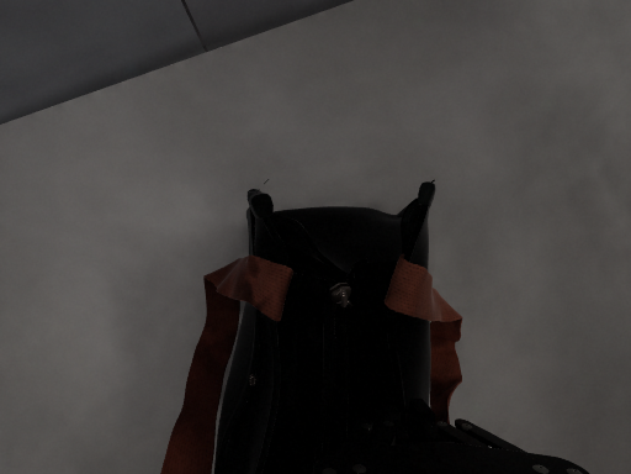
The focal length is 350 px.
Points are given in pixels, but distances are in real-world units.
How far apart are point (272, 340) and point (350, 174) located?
0.819ft

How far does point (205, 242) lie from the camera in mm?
367

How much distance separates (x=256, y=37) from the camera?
15.41 inches

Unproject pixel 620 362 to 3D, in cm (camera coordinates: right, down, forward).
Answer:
(31.6, 12.9, 36.2)

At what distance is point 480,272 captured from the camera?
36.9 cm

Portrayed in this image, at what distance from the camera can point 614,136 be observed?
0.39m

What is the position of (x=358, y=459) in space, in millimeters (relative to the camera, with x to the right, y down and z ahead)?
(15, 76, 120)

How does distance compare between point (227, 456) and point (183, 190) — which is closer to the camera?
point (227, 456)

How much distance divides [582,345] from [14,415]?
57.9 centimetres

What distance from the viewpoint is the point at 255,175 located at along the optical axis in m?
0.38

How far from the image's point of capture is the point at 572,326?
365mm

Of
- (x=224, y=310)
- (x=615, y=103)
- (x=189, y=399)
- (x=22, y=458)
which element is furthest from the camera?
(x=615, y=103)

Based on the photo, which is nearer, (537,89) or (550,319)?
(550,319)

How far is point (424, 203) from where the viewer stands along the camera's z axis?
170mm

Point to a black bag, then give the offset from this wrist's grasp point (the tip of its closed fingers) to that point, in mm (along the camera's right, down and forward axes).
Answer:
[344, 326], offset (-28, -46, -2)

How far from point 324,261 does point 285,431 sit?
0.290ft

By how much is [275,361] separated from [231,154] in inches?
10.58

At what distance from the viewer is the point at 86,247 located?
364 mm
